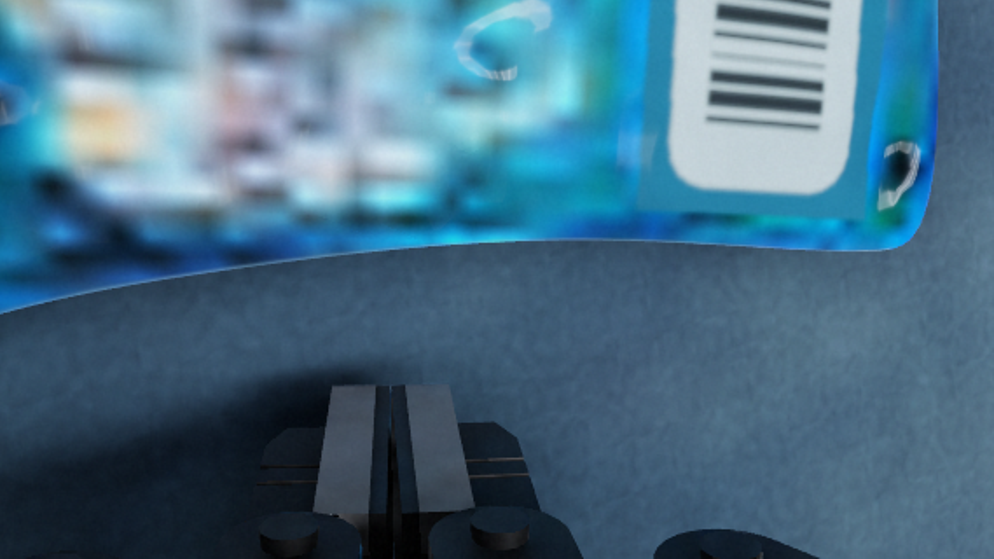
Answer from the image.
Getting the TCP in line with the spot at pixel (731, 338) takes 2 in right and 0 in up.
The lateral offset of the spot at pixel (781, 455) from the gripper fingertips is 2 in right.
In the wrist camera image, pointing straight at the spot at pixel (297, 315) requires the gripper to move up.
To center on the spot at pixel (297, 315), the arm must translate left.
